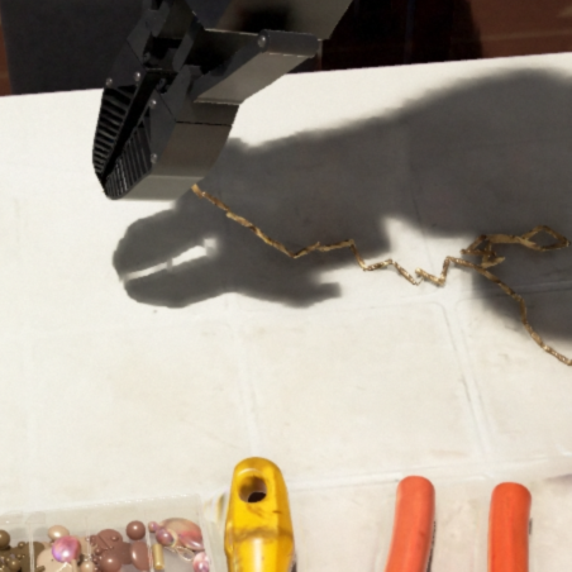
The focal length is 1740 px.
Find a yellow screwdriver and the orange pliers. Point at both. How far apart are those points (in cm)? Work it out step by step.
Yellow screwdriver: pixel (273, 547), depth ≈ 65.4 cm
Orange pliers: pixel (406, 548), depth ≈ 65.4 cm
Difference in the image plane ≈ 5.0 cm
Depth difference = 65.4 - 65.4 = 0.0 cm
Total distance = √(difference in the image plane² + depth difference²) = √(5.0² + 0.0²) = 5.0 cm
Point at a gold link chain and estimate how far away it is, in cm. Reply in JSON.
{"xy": [446, 263], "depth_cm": 77.3}
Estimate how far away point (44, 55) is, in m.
0.953
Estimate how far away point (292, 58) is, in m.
0.650
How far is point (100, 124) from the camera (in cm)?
73.3
